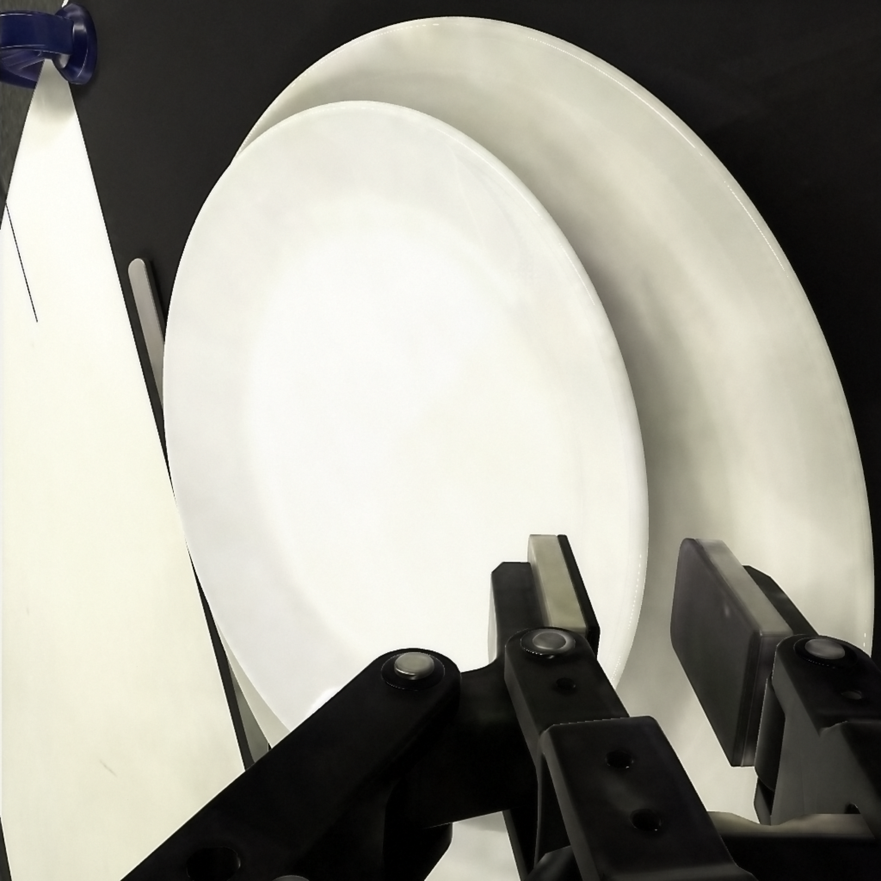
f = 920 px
Operator: Give the along-axis distance from the fingertip plane to point [70, 20]. Give it in millimetres.
Robot: 251 mm
Operator: How far must the arm move sideways so the gripper is aligned with point [502, 398] in millimetres?
Robot: left 17 mm
Operator: Before approaching point [150, 174], how far must I move horizontally and vertically to be lined up in millimetres?
Robot: left 144 mm, up 68 mm
Operator: What lateral offset separates point [70, 20] from the gripper's fingertips in millimetres?
Robot: left 179 mm
Operator: Along the gripper's own up/down axis, how far is point [502, 398] from the gripper's pointing line in millimetres?
Robot: up 18 mm
Operator: What's the distance to point [502, 398] from the camera position in millimetres?
Robot: 225 mm
Operator: How far ahead of the fingertips, along the gripper's axis, is point [150, 174] in millimetres?
Robot: 223 mm
